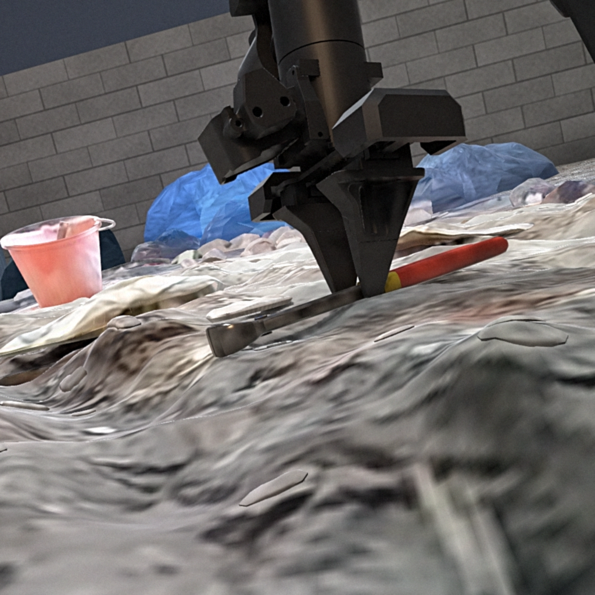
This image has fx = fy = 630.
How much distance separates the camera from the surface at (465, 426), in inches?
6.8
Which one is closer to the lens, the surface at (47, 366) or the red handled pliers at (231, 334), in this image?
red handled pliers at (231, 334)
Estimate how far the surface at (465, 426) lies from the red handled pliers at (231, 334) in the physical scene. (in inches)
7.5
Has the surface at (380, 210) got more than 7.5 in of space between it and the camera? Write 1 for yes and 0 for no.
1
